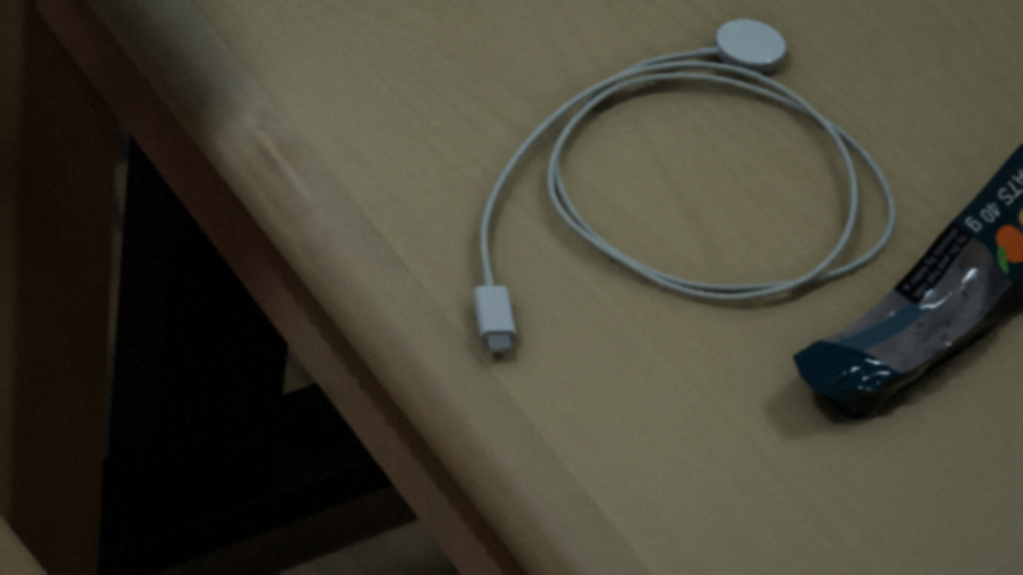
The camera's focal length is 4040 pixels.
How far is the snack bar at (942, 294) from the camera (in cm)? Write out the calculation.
Actual size ≈ 3.6 cm
Edge pixels: (915, 265), (982, 337)
Size in pixels = √((982 - 915)² + (337 - 265)²) = 98 px
Distance from the camera = focal length · actual size / size in pixels = 4040 · 3.6 / 98 = 148.4 cm
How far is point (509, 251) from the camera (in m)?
1.465
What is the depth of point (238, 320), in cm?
221.4
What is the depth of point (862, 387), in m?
1.410
